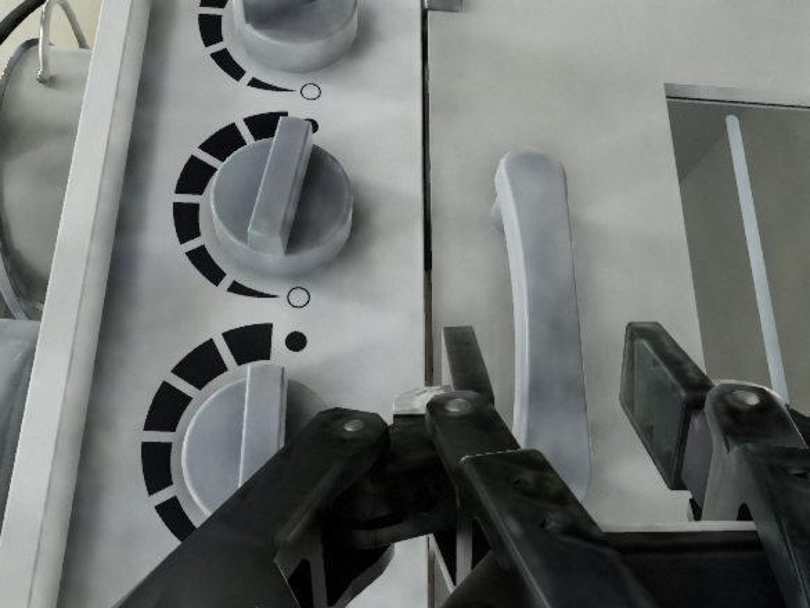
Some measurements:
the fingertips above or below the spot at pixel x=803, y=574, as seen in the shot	Above
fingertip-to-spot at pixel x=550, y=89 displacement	Right 1.4 cm, up 5.4 cm, forward 9.7 cm
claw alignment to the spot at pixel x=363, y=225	Left 4.5 cm, up 1.9 cm
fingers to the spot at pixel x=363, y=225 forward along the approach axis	5.4 cm
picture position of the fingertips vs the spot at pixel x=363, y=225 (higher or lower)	Lower
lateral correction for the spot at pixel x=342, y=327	Left 5.0 cm
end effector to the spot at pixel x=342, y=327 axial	3.1 cm
